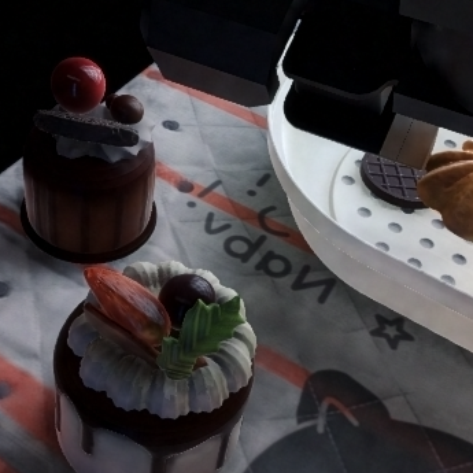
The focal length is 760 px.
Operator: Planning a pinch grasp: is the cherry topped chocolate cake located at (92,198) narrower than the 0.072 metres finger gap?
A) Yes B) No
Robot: A)
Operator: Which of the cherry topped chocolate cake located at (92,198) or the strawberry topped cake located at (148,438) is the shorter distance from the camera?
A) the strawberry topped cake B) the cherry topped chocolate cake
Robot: A)
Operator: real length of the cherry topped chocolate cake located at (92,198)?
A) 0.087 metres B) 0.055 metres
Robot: A)
